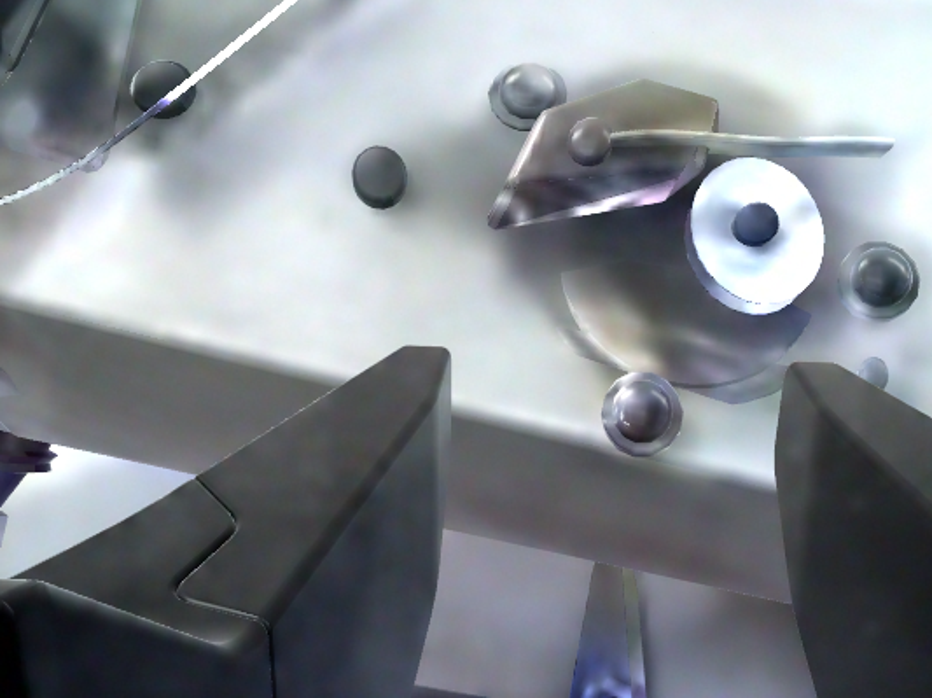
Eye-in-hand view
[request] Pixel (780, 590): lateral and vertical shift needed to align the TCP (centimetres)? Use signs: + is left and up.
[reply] (-3.5, -8.8)
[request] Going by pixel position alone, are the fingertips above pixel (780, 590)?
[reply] yes
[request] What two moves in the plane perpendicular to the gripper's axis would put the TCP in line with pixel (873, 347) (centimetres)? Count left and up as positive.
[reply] (-4.1, -2.9)
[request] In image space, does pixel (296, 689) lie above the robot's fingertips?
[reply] no
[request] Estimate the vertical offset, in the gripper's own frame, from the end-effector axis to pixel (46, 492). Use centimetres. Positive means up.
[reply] -16.1
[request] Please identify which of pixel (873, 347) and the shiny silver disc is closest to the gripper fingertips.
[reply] shiny silver disc
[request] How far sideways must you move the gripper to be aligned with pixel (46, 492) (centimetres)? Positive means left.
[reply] 16.4
